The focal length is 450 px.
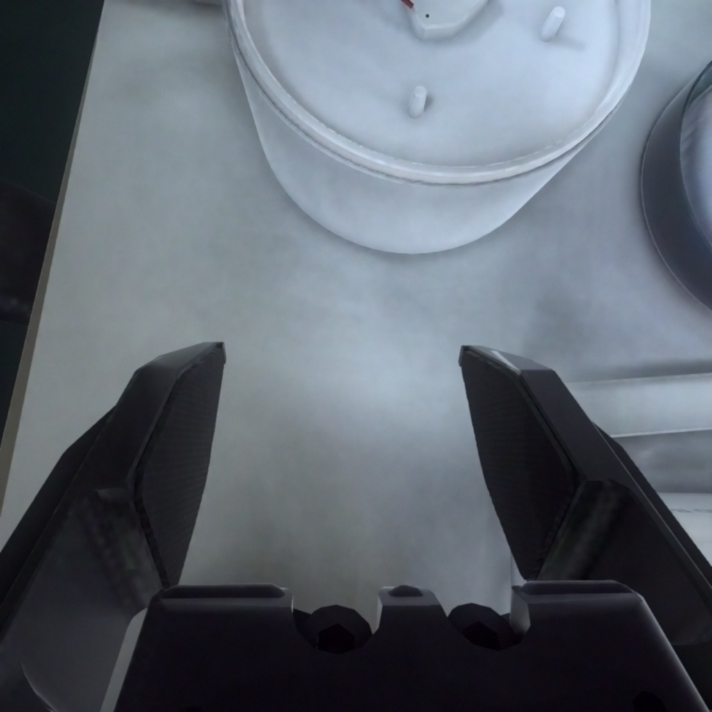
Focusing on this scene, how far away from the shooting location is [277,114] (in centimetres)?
16.8

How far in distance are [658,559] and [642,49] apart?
20.4 centimetres

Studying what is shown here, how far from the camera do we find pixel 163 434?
66 mm

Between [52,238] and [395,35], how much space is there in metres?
0.204

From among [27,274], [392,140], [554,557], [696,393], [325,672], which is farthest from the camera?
[27,274]

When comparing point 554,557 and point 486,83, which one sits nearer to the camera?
point 554,557

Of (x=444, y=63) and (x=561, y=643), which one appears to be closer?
(x=561, y=643)

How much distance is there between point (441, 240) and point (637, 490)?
0.184 meters

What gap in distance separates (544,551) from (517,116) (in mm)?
179

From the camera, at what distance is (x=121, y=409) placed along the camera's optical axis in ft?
0.220

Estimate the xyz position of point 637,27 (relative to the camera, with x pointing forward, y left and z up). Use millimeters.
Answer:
(179, -113, 131)

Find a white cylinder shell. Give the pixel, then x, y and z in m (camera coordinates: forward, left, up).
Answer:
(396,221), at (0.201, -0.018, 0.060)

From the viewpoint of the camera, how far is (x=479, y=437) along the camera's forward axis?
9.8 cm

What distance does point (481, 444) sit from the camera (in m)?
0.097

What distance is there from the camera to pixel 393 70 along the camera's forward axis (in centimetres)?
18.6

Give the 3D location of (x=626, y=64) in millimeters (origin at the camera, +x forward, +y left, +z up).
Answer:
(178, -108, 116)

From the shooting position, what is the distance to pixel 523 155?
184mm

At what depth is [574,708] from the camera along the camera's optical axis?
26 mm
